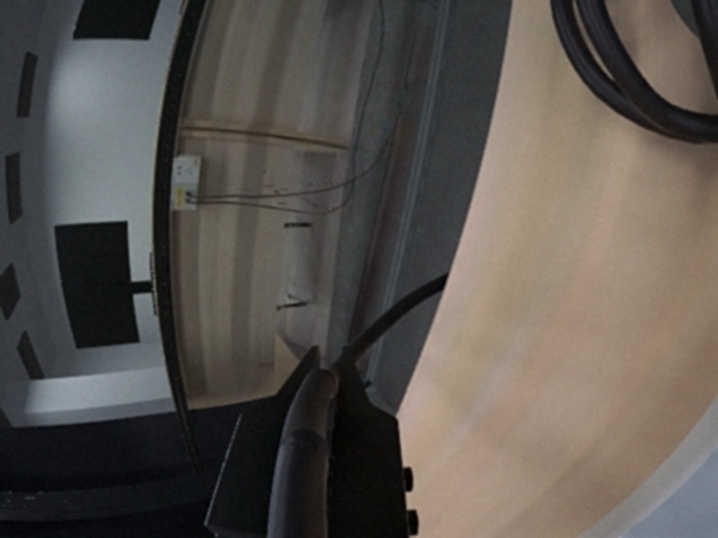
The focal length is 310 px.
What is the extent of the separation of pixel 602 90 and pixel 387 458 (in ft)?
0.315

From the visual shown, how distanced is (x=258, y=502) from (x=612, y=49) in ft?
0.355

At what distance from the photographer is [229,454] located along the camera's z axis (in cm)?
4.6

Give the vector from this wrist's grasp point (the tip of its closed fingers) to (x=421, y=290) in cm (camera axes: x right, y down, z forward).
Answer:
(4.0, -1.2, 6.1)

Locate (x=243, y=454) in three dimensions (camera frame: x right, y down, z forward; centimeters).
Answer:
(-2.1, 3.4, 4.7)

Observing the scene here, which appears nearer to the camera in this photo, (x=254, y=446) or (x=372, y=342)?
(x=254, y=446)

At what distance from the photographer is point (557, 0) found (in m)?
0.051

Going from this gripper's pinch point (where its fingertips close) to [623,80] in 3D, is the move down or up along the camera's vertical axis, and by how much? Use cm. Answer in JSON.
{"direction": "up", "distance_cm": 6.3}

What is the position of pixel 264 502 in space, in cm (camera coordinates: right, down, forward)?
(-1.5, 3.7, 3.8)

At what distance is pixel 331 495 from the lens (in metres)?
0.041

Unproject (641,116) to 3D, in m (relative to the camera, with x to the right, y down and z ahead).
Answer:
(0.067, -0.036, 0.046)

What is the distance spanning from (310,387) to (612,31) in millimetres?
101

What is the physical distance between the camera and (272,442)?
0.050m

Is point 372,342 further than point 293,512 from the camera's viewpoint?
Yes

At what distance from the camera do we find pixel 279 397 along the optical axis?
0.063 m

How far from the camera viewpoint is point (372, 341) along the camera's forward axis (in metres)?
0.127

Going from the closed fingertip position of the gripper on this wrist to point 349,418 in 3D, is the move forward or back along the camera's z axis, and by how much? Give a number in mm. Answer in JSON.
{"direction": "back", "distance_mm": 36}

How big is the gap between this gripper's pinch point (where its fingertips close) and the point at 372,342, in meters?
0.039

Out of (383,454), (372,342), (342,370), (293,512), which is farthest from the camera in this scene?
(372,342)

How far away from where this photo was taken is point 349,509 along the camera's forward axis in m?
0.038

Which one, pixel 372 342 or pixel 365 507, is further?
pixel 372 342

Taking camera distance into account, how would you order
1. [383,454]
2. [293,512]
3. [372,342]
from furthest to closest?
[372,342]
[383,454]
[293,512]

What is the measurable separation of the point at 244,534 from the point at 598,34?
4.42 inches

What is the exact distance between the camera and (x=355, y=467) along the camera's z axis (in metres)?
0.046

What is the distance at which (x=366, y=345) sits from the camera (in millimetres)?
123
